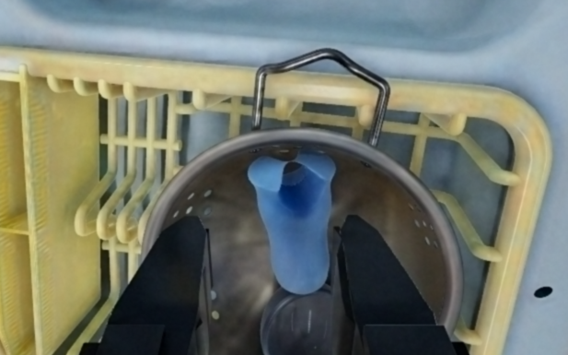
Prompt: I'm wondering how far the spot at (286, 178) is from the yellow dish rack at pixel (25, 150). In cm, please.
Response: About 8.6 centimetres, straight-line.

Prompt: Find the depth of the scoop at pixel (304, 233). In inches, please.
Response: 5.5 inches.

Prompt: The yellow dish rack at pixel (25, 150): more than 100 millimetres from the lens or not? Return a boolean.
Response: true

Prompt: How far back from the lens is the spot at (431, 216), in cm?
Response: The camera is 14.3 centimetres from the spot at (431, 216).

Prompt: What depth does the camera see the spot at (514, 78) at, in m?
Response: Estimated at 0.142 metres.

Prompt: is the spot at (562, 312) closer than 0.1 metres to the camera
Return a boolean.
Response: false

